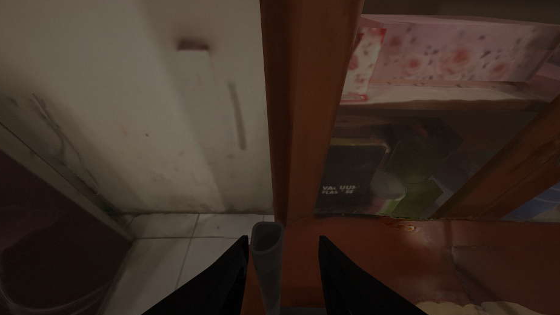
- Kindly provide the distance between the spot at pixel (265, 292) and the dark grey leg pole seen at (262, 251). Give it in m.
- The distance is about 0.061 metres.
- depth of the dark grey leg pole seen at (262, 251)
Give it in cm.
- Depth: 7.4 centimetres.
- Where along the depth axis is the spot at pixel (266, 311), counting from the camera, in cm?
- 15.7 centimetres.
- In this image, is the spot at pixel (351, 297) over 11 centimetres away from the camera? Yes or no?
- No
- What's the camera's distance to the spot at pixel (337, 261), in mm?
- 74 millimetres from the camera.
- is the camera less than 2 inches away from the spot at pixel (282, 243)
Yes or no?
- No
